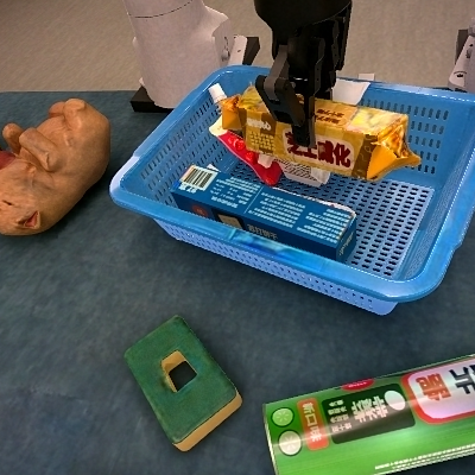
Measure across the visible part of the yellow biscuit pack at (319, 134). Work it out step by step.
Actual span ≈ 19.2 cm
Edge pixels: (222, 117), (413, 152)
Span in the image = √((413 − 222)² + (152 − 117)²) = 194 px
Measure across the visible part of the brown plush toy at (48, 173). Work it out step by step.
Actual span ≈ 13.9 cm
Edge pixels: (2, 131), (78, 201)
Span in the image = √((78 − 2)² + (201 − 131)²) = 103 px
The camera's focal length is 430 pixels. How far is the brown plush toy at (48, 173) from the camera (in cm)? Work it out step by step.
Depth = focal length × actual span / span in the image = 430 × 13.9 / 103 = 58.0 cm
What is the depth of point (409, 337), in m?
0.411
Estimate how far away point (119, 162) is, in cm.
67.7
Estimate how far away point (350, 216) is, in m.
0.420
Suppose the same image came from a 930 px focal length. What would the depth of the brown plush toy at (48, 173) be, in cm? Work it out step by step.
Depth = focal length × actual span / span in the image = 930 × 13.9 / 103 = 125.5 cm
